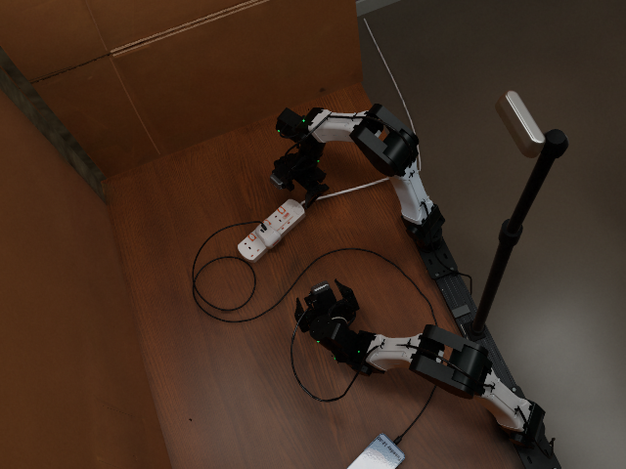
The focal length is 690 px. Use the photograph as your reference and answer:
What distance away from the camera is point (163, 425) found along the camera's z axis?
164.3 centimetres

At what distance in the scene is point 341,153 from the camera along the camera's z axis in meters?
1.898

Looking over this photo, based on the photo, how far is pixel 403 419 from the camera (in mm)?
1579

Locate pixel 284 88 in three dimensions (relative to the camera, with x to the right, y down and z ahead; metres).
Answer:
(-0.080, -0.404, 1.896)

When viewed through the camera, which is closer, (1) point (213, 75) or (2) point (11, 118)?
(2) point (11, 118)

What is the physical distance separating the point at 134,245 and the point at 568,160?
1678 mm

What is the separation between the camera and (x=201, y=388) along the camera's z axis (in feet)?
5.479

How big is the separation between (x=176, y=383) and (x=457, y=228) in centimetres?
130.0

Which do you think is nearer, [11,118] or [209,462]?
[11,118]

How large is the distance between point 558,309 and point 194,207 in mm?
1325

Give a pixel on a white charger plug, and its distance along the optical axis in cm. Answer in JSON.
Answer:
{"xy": [272, 239], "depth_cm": 175.4}

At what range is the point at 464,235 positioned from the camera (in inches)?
100.26

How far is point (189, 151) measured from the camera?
196.6 centimetres

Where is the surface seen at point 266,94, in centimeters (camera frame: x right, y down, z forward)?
(-12.8, -38.7, 189.1)

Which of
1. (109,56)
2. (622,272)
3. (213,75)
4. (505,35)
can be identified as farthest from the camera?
(505,35)

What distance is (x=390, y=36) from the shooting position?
298.0 centimetres

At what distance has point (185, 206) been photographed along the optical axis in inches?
74.45

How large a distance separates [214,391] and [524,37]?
206.0cm
